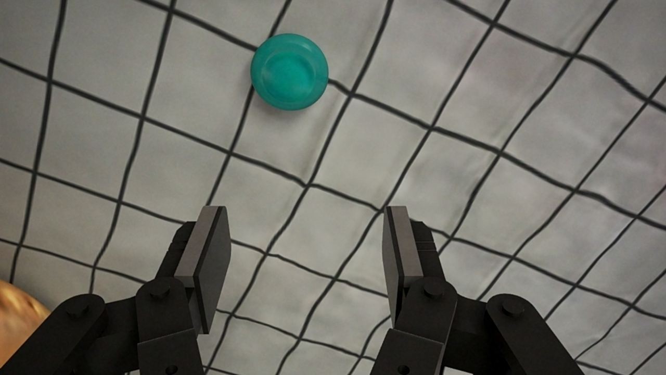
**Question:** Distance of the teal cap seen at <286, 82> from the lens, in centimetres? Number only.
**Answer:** 19.8

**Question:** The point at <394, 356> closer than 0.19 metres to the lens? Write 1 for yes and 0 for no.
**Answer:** 1

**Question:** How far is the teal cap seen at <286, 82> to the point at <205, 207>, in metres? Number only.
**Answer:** 0.062

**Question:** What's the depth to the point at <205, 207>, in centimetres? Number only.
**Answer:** 16.5

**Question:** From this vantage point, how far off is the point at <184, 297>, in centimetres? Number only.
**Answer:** 12.8

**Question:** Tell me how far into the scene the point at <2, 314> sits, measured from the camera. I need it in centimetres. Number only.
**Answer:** 23.5

